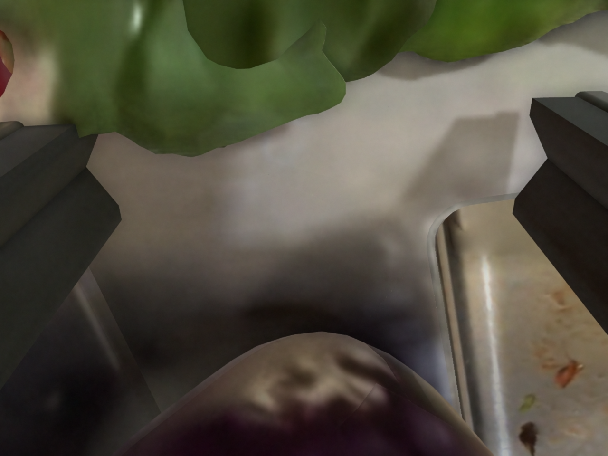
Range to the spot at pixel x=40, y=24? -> ~7.2 cm
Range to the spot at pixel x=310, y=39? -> ~7.5 cm
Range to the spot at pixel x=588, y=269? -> ~7.3 cm
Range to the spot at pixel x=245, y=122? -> ~8.1 cm
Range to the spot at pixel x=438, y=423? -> ~10.8 cm
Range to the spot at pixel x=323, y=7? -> ~7.3 cm
